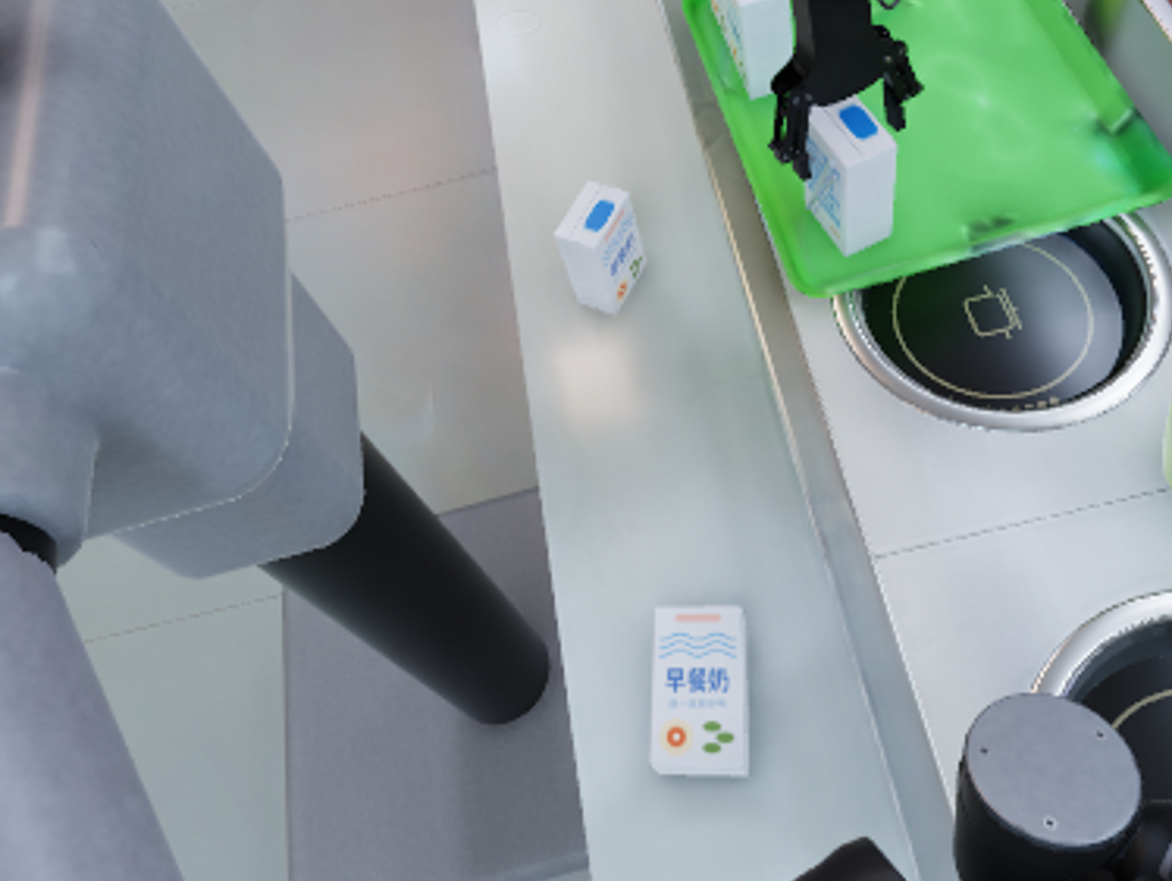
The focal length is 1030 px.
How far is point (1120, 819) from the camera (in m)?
0.347
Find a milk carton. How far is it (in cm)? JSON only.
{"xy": [606, 214], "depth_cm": 85.4}
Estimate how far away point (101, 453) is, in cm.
48.7
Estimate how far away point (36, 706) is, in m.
0.368
